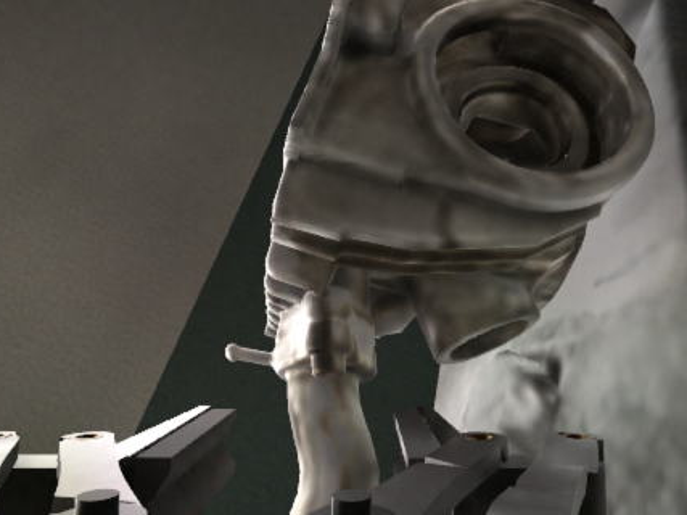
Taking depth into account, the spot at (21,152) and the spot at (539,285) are 104.0cm apart.
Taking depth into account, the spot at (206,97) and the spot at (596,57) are 111.0cm apart.
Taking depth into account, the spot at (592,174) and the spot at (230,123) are 110.1cm apart.
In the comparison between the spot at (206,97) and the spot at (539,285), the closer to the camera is the spot at (539,285).
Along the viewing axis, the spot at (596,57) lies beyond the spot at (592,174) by 2.8cm.
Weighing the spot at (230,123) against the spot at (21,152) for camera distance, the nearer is the spot at (21,152).
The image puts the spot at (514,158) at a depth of 25.3cm.
